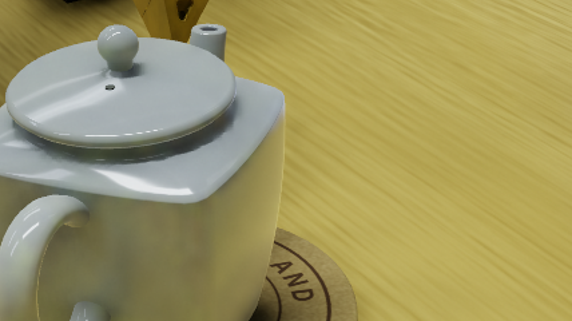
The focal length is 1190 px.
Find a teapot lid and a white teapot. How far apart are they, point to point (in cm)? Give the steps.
Teapot lid: pixel (112, 78), depth ~ 26.5 cm
White teapot: pixel (126, 256), depth ~ 26.0 cm
Gap across the image ~ 4.0 cm
Depth gap = 26.5 - 26.0 = 0.5 cm
Distance = sqrt(gap across the image**2 + depth gap**2) = sqrt(4.0**2 + 0.5**2) = 4.0 cm
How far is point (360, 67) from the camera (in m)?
0.46
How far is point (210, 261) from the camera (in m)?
0.26
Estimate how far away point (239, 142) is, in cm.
26.6
